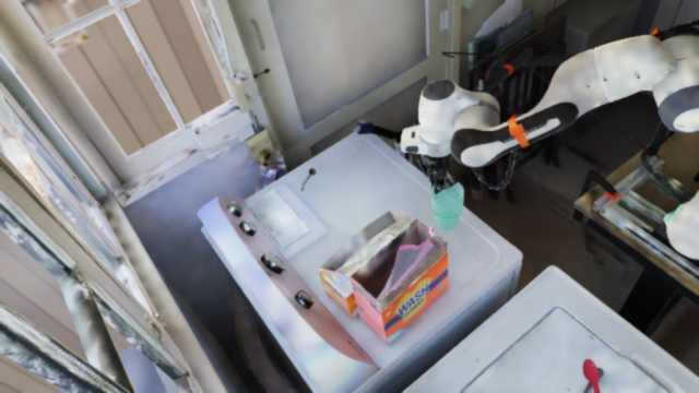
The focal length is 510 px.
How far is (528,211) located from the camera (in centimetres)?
256.8

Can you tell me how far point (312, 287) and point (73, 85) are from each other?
31.68 inches

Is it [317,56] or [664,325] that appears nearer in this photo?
[317,56]

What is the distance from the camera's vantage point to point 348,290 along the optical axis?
4.096 feet

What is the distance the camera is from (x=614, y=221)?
4.890ft

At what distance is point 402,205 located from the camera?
1.54 meters

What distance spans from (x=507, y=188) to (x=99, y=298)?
2.15 m

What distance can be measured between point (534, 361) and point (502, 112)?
1311 millimetres

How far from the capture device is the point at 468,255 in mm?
1402

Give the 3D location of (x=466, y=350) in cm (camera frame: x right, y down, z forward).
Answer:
(28.6, 37.7, 123.5)

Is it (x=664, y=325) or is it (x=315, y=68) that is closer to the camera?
(x=315, y=68)

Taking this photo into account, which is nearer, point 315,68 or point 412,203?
point 412,203

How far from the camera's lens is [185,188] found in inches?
65.57

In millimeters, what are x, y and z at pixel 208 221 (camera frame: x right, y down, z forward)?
(-395, 69, 1414)

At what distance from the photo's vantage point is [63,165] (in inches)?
51.88

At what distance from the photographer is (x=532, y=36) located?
2.08 m

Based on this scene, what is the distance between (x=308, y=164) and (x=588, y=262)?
4.776 ft
